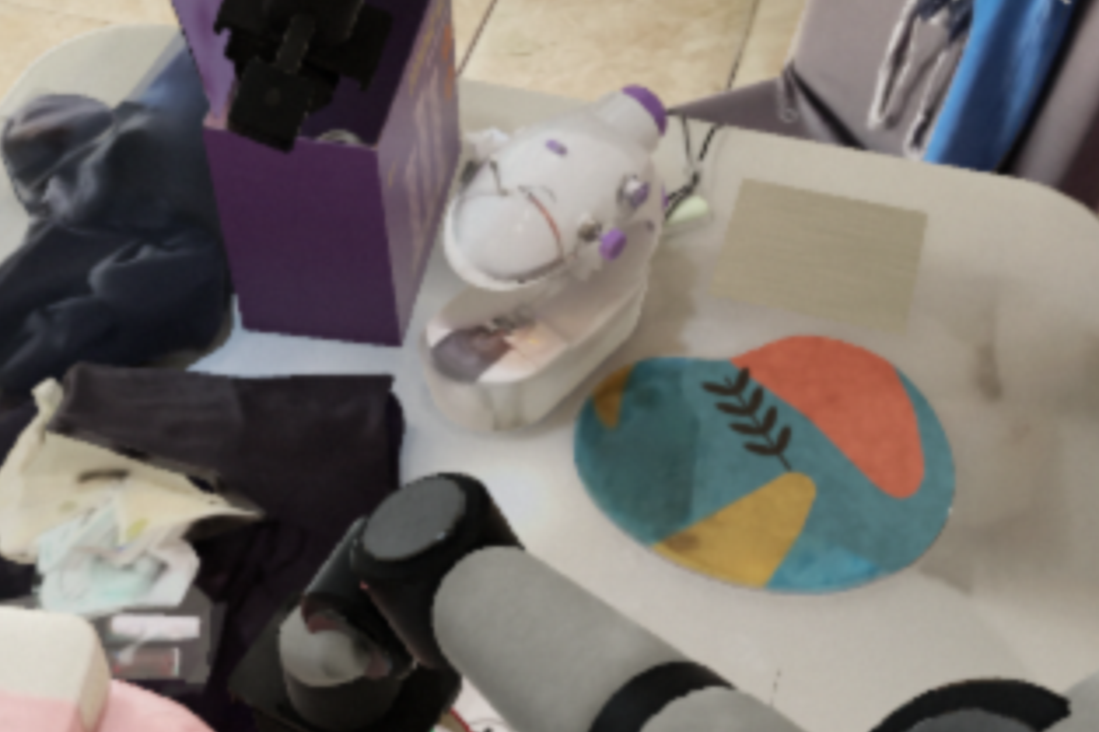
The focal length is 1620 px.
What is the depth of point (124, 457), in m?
0.976
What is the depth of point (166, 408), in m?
0.989
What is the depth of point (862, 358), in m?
1.116
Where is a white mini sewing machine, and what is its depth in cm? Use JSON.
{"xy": [572, 292], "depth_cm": 109.7}
